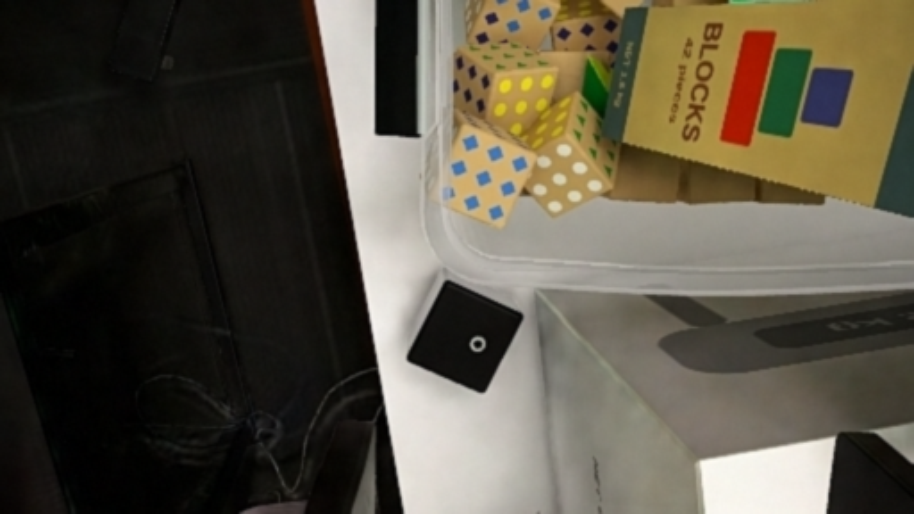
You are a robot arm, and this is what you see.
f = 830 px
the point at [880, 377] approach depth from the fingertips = 0.25 m
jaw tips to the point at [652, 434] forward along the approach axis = 0.25 m
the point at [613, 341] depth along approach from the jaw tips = 0.38 m
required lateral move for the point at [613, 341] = right
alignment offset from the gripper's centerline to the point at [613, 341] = right 0.08 m and down 0.11 m
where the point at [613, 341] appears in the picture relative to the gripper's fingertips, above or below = above
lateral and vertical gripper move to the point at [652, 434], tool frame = right 0.08 m and down 0.11 m
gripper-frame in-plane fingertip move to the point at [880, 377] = right 0.20 m and down 0.08 m
